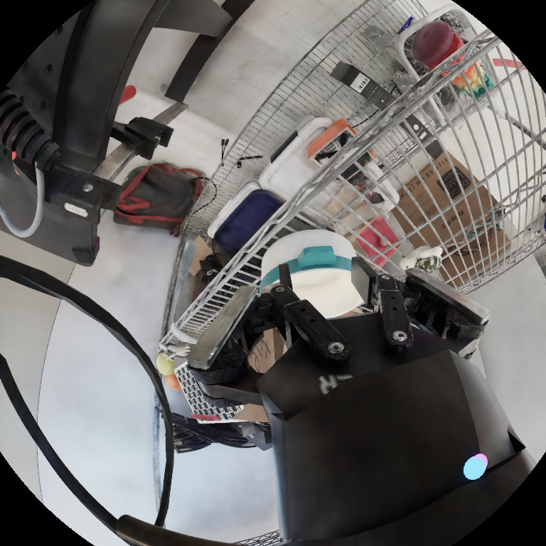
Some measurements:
1. In the wrist camera image, does the gripper need to move up or down to point straight at the spot at pixel x=435, y=215?
up
2. In the wrist camera image, does the gripper need to move up or down to point straight at the spot at pixel x=384, y=114?
up
3. Q: lateral offset of the spot at pixel x=384, y=114 from the end effector's fingertips. Give it in millimetres.
60 mm right
4. Gripper needs to go left or right to reach the spot at pixel x=435, y=215?
right
5. The spot at pixel x=377, y=236 sideways from the fingers: how far, in millimetres?
236 mm right
6. Approach-axis distance from fingertips to the spot at pixel x=377, y=236, please. Give it in millimetres.
373 mm
